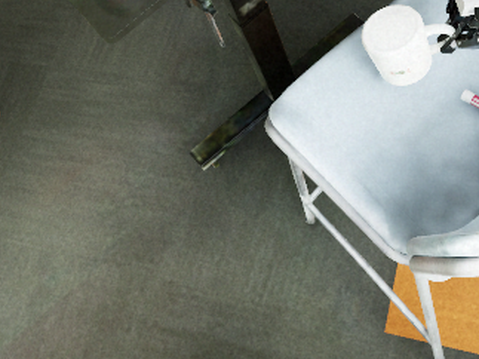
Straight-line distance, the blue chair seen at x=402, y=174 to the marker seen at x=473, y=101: 6.8 inches.
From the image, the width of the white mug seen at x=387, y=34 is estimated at 5.0 inches.
